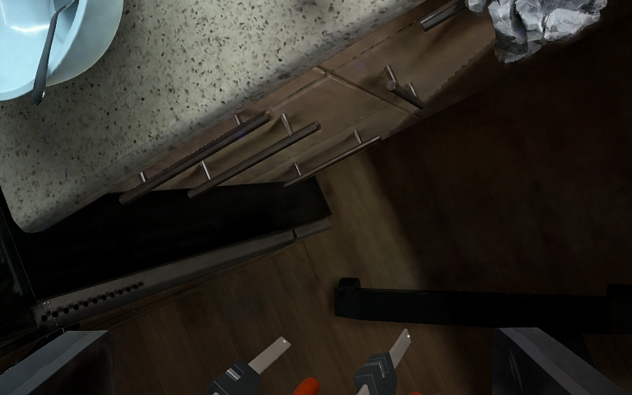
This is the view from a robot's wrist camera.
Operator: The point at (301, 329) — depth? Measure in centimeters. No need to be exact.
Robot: 134 cm
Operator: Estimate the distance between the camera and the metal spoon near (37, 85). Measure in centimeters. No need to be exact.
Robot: 34 cm
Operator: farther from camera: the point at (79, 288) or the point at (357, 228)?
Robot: The point at (357, 228)
